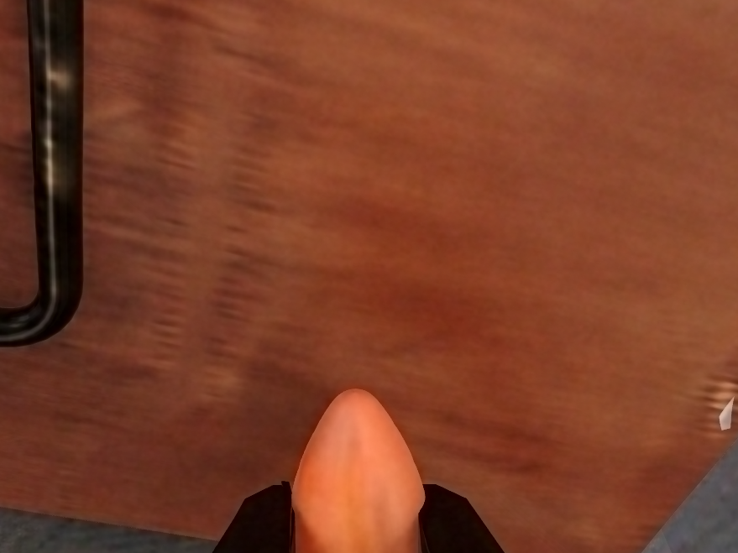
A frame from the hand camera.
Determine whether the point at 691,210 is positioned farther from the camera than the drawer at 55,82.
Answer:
Yes.
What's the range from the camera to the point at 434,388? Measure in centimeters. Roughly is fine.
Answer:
19 cm.
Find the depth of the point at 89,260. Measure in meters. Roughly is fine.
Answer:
0.17 m.
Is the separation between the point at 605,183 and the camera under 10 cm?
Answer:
No.
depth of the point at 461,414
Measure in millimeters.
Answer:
200 mm.
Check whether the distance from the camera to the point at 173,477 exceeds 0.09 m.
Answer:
Yes.
